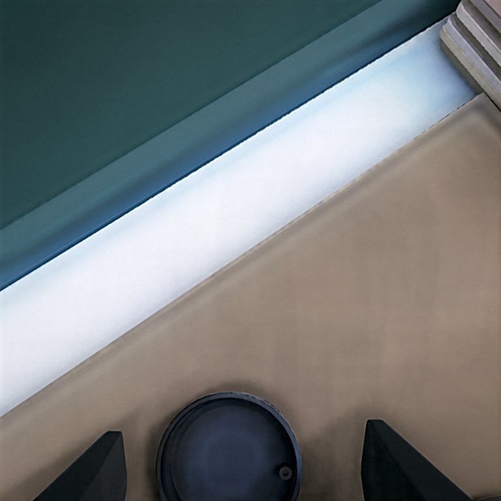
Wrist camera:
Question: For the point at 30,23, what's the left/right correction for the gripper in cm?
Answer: left by 6.2

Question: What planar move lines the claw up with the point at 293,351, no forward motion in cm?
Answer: right by 1.1 and up by 0.8

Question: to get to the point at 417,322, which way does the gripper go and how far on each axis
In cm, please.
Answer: right by 4.0, up by 1.4 and forward by 2.4

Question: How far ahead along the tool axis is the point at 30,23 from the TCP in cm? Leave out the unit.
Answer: 9.2

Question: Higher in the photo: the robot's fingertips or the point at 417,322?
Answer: the point at 417,322

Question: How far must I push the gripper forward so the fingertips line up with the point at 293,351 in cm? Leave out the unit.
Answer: 2.2

